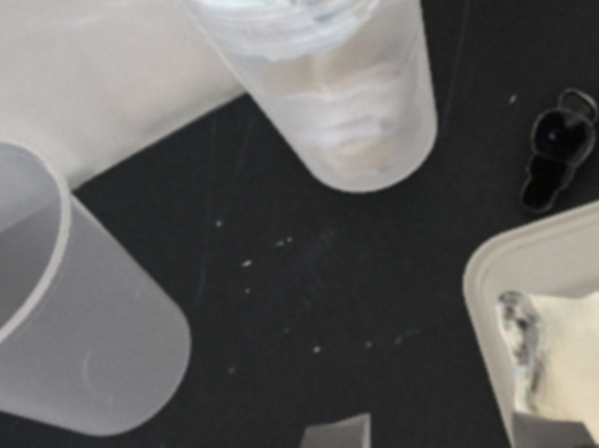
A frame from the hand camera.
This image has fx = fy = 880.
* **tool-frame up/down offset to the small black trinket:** up 7.2cm
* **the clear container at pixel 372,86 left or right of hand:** left
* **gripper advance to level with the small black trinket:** 12.6cm
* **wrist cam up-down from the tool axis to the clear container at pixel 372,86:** up 9.5cm
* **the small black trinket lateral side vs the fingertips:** right
